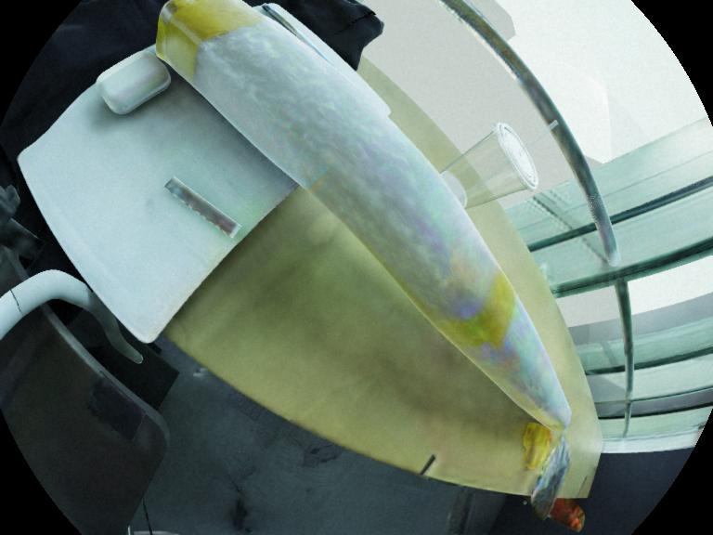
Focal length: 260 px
**how far away is the small white case at (130,86) from the camera in this shot
(1) 10.1cm
(2) 17.6cm**
1

**nearer the camera? the long wrapped package at (330,165) or the grey plastic bag at (542,493)
(1) the grey plastic bag
(2) the long wrapped package**
2

**What is the distance between the small white case at (130,86) and the long wrapped package at (330,165), measured point to point?
(1) 5.4cm
(2) 9.3cm
(3) 3.2cm
(4) 15.9cm**
4

**I'd like the distance from the camera to the clear plastic container at (526,172).
(1) 16.4cm
(2) 10.7cm
(3) 25.2cm**
3

**Say the depth of the surface at (434,170).
(1) 30.4cm
(2) 9.3cm
(3) 16.8cm
(4) 55.1cm**
3

